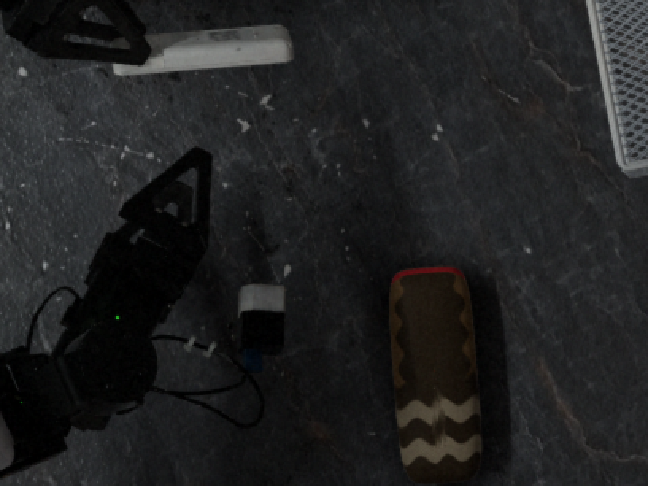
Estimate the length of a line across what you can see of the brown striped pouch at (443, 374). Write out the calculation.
Physical size ≈ 6.2 cm
Opposite edges: (393, 378), (477, 372)
Size in pixels = sqrt((477 - 393)^2 + (378 - 372)^2) = 84 px
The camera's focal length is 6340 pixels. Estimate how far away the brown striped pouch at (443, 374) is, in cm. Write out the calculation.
Depth = focal length * physical size / size in pixels = 6340 * 6.2 / 84 = 468.0 cm
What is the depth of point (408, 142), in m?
4.71
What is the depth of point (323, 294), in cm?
470.1
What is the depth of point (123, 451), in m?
4.69
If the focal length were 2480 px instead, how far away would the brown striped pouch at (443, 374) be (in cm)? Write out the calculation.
Depth = focal length * physical size / size in pixels = 2480 * 6.2 / 84 = 183.0 cm
